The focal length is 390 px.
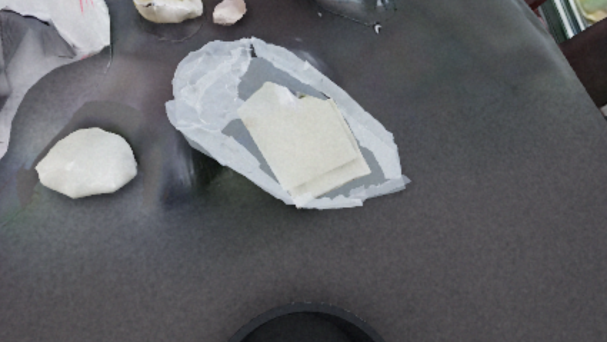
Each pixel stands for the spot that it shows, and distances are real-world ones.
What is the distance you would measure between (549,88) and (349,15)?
25.5 centimetres

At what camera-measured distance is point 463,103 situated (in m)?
0.453

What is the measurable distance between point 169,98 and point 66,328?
0.241m

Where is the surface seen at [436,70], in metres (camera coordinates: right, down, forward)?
(0.155, -0.117, 0.454)

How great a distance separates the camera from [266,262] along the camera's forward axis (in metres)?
0.402

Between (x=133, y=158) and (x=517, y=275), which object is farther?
(x=517, y=275)

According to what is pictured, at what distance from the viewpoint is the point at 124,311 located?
1.244ft

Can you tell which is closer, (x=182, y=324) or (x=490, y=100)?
(x=182, y=324)

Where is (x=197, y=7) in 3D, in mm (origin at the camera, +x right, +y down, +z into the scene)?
(-115, -177, 415)

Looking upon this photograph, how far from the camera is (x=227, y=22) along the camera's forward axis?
0.418 m

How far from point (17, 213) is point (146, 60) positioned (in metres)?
0.196

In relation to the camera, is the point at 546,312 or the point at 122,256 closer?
the point at 122,256

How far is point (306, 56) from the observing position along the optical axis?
0.436m

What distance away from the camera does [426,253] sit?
0.425 meters

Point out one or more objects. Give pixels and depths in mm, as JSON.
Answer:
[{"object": "pale yellow dumpling wrappers", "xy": [279, 118], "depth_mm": 401}]

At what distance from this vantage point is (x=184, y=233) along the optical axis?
0.395m

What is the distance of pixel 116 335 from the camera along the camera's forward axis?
37.5cm

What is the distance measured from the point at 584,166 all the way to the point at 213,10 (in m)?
0.463
